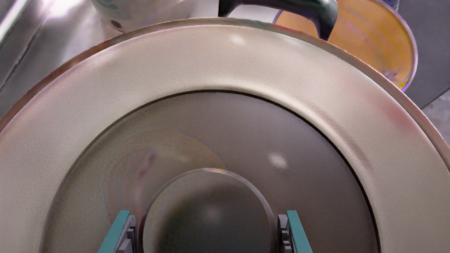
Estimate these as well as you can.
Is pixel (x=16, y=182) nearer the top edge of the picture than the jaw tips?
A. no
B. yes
B.
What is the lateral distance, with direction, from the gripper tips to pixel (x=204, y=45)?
Left: 0.6 centimetres.
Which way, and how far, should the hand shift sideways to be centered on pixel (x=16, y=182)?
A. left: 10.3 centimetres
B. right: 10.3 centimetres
A.
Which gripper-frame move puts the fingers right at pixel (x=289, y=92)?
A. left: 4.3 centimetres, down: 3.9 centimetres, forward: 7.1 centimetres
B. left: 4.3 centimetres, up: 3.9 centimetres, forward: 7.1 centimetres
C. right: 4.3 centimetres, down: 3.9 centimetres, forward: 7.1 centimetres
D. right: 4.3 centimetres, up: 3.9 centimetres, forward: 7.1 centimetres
D.
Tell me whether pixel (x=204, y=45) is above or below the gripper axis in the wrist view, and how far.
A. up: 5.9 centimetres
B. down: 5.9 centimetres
A.
